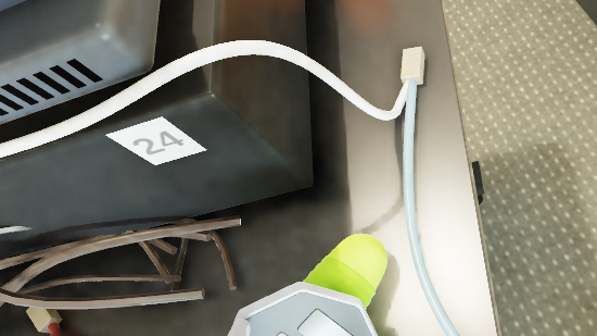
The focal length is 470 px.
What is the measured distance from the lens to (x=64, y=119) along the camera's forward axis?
242 mm

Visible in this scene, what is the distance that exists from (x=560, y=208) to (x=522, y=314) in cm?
23.7

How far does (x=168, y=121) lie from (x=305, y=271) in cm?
10.3

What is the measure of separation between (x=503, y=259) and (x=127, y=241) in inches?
31.95

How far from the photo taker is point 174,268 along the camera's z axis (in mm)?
309

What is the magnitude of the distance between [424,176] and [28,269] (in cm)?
23.2

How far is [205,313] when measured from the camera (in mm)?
282

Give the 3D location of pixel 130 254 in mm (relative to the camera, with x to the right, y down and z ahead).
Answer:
(-102, 59, 331)

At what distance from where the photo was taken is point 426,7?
307 millimetres

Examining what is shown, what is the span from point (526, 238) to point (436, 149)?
76.8 cm

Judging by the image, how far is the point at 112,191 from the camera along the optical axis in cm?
27.4

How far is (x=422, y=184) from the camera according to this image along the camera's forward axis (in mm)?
251

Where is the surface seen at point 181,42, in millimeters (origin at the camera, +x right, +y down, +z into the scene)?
(-45, -51, 228)

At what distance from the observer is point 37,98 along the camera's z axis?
0.22 metres

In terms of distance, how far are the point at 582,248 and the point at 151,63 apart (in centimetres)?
89.9

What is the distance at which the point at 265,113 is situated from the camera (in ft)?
0.79

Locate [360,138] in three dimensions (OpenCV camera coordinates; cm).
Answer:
(4.0, -1.6, 28.5)

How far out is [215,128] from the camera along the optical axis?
22.5 centimetres
